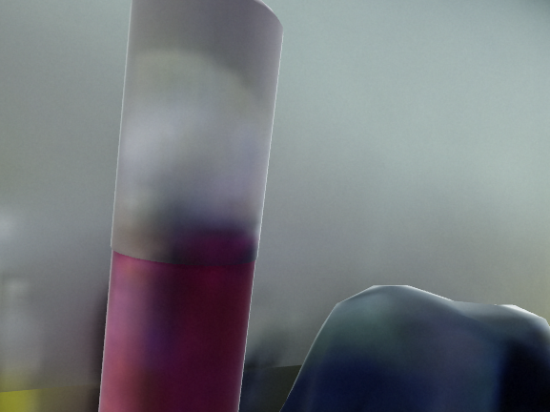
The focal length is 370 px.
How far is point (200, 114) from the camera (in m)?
0.10
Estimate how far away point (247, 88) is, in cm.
10.8
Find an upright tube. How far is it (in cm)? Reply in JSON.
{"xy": [146, 372], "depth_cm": 10.9}
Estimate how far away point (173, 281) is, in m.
0.11
